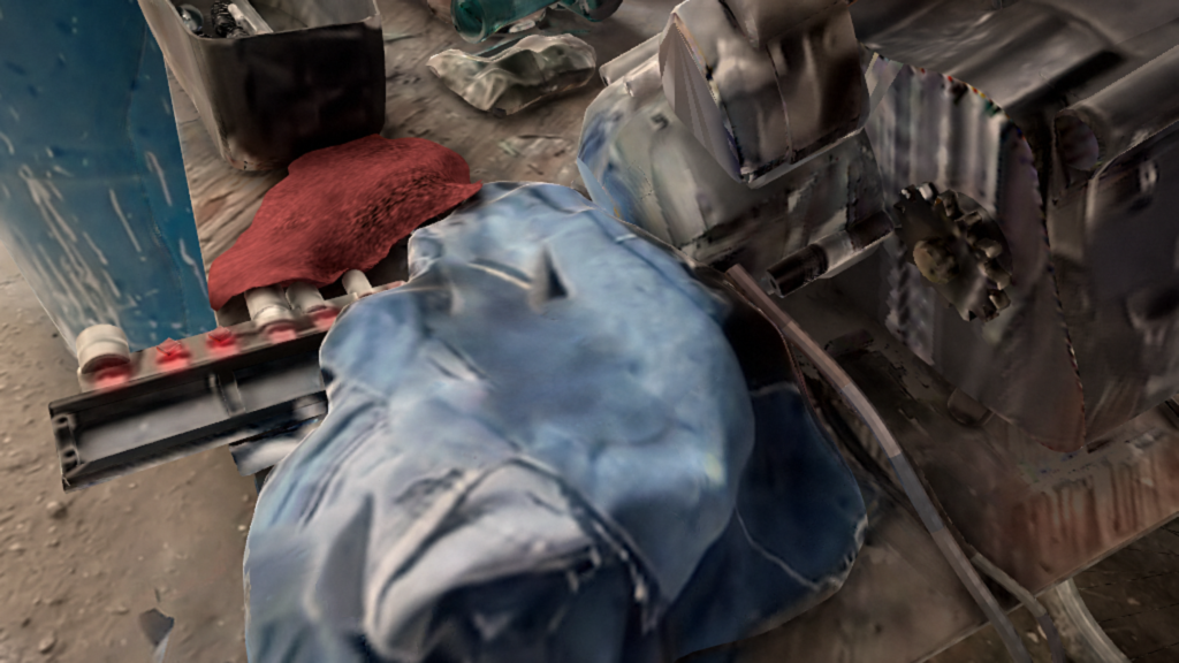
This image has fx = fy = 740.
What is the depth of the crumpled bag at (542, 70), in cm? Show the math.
Physical size ≈ 12.3 cm
Endpoints: (448, 87), (595, 61)
Size in pixels = √((595 - 448)² + (87 - 61)²) = 149 px
Depth = focal length × physical size / size in pixels = 740 × 12.3 / 149 = 61.1 cm
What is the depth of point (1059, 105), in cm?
23.7
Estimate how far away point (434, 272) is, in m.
0.356
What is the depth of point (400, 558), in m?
0.232
